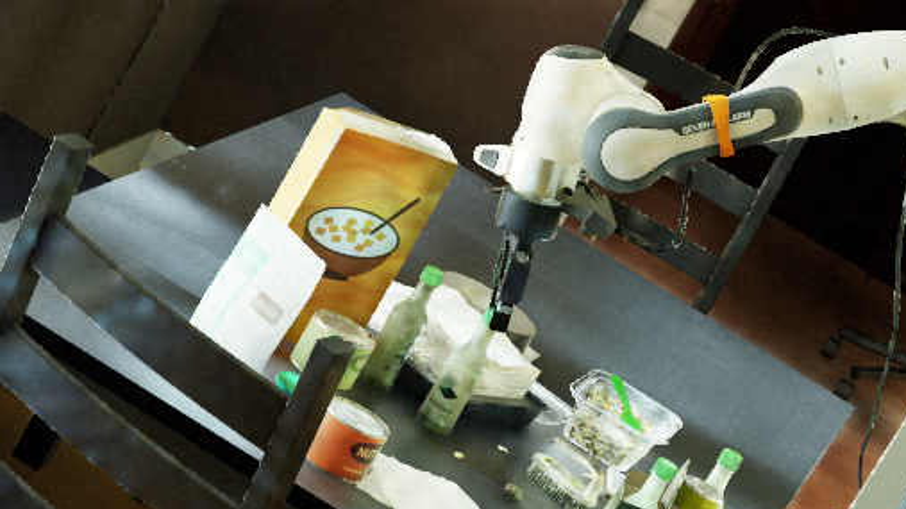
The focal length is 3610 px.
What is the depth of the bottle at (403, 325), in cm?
449.7
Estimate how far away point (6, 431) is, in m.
5.829
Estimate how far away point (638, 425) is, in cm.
472.6
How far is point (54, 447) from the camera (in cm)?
575.5
